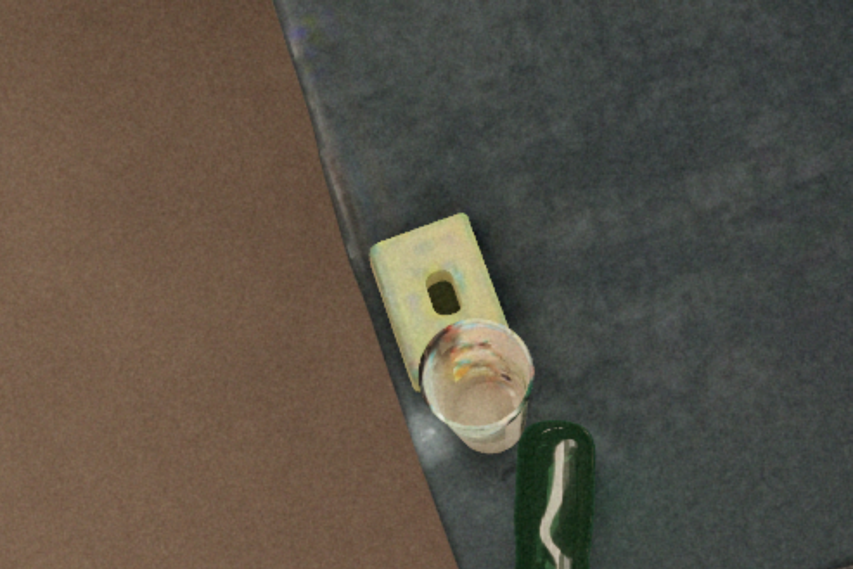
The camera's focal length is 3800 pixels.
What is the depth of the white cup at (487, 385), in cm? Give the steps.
Real size ≈ 9.7 cm
Edges: (434, 335), (525, 421)
Apparent size = √((525 - 434)² + (421 - 335)²) = 125 px
Depth = focal length × real size / apparent size = 3800 × 9.7 / 125 = 294.9 cm
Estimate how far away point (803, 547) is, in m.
2.80
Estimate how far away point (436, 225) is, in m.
2.86
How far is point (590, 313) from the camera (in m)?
2.87
